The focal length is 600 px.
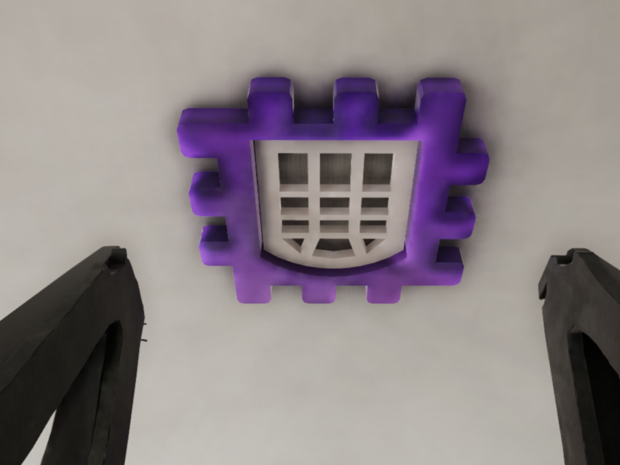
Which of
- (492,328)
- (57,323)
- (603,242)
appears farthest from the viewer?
(492,328)

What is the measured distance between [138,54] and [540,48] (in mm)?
65

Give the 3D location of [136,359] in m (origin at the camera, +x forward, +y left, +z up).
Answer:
(0.104, 0.030, -0.022)

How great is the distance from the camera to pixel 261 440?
0.183 meters

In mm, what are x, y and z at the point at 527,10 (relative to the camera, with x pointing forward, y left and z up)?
(92, -33, 34)

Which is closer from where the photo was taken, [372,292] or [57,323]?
[57,323]

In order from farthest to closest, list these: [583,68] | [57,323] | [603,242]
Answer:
[603,242] → [583,68] → [57,323]

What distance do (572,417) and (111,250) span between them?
7.7 cm

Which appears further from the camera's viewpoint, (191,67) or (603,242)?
(603,242)

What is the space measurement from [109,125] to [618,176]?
0.095m

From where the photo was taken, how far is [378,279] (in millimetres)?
125

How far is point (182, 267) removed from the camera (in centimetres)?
13.2

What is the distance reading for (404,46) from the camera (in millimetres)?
96

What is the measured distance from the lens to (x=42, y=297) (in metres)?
0.083

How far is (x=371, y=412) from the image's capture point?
171 millimetres

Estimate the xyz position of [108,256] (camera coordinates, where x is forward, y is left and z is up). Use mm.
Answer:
(97, 32, -4)

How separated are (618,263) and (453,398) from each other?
0.060 m

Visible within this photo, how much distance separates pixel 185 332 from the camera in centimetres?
14.7

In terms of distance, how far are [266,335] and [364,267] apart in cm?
3.6

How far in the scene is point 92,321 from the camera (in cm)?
8.4

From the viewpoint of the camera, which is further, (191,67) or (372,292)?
(372,292)

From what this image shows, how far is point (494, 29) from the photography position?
94mm
